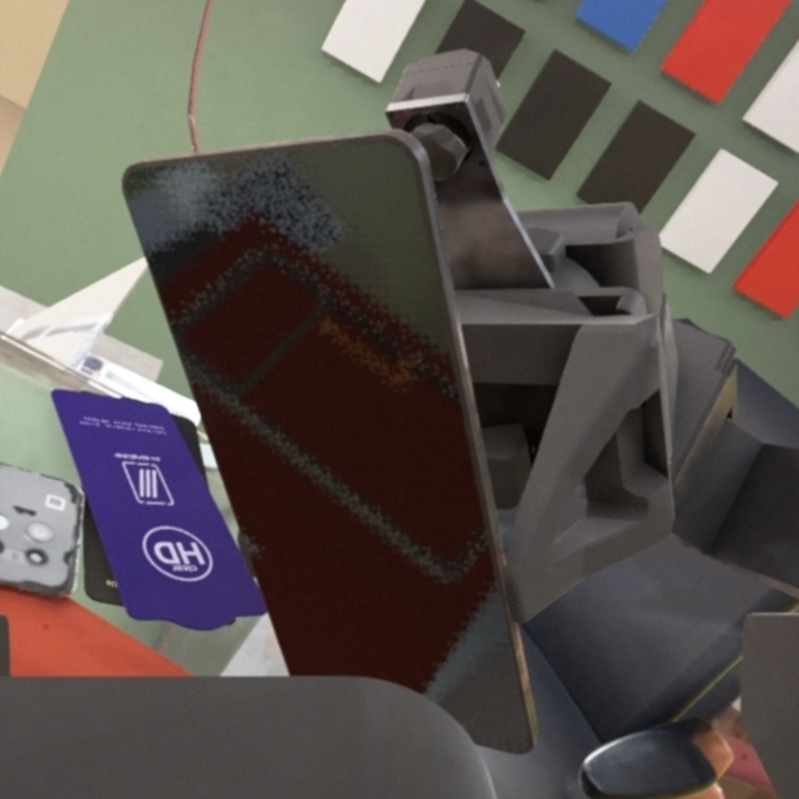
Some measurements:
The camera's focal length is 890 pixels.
The black screen guard card located at (93,555): left or right of the hand?
(A) left
(B) right
Answer: (A)
In gripper-forward terms, how far away is the black screen guard card located at (93,555) from the tips?
(A) 0.273 meters
(B) 0.136 meters
Answer: (A)
Estimate the camera's range to the purple screen guard card located at (114,437).
(A) 0.097 meters
(B) 1.024 meters
(C) 0.467 meters
(D) 0.213 meters
Answer: (C)
Sideways, where's the purple screen guard card located at (114,437) compared to the fingertips?
(A) right 0.125 meters
(B) left 0.125 meters
Answer: (B)
Please find the distance between the point at (326,290) and the gripper's fingertips.
(A) 0.088 meters
(B) 0.124 meters
Answer: (A)
